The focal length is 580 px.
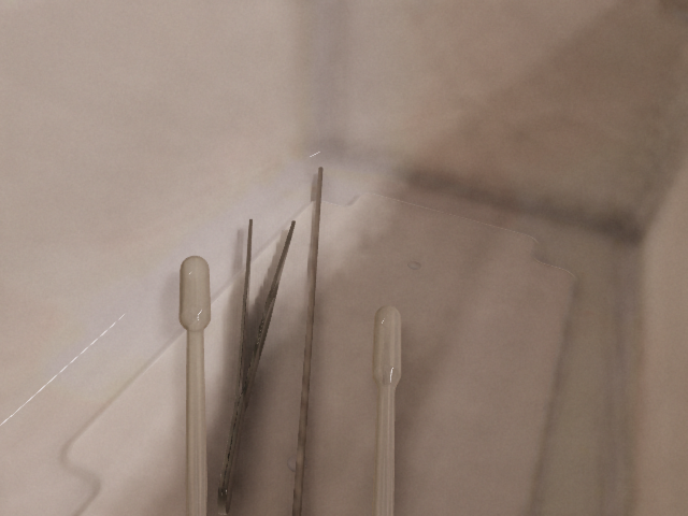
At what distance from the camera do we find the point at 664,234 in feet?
0.792

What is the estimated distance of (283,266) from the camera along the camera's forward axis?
246 mm

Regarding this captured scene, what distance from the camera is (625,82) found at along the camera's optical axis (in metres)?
0.261

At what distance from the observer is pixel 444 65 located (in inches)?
11.46

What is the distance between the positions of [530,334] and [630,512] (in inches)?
3.01

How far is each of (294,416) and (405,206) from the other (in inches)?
5.63

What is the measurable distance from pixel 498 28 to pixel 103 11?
17.6 cm

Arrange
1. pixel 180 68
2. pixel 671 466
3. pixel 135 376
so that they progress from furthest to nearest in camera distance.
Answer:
pixel 180 68 > pixel 135 376 > pixel 671 466

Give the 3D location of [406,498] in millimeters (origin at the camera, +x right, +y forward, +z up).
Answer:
(19, 169, -71)

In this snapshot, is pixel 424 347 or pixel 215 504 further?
pixel 424 347

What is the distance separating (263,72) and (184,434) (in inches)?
6.92

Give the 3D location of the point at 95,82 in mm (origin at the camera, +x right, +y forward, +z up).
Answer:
(-83, 193, 59)

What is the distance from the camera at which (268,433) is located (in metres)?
0.185

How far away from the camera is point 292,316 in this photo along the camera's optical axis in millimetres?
229

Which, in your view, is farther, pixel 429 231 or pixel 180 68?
pixel 429 231

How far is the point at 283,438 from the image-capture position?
184 millimetres

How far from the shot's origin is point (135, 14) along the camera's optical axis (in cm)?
20.1
